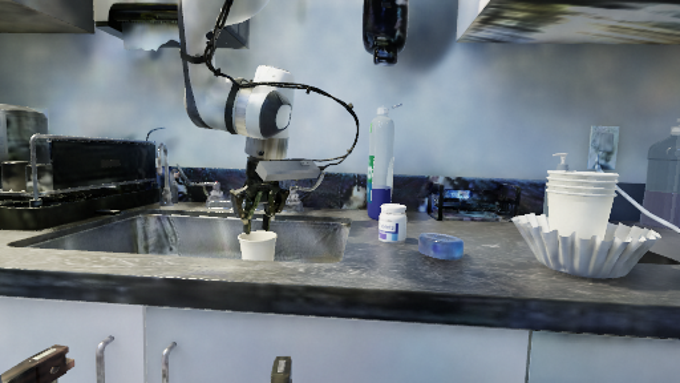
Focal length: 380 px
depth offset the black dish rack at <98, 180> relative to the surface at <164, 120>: -26 cm
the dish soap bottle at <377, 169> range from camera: 87 cm
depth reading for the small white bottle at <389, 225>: 66 cm
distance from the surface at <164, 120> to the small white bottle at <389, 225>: 77 cm
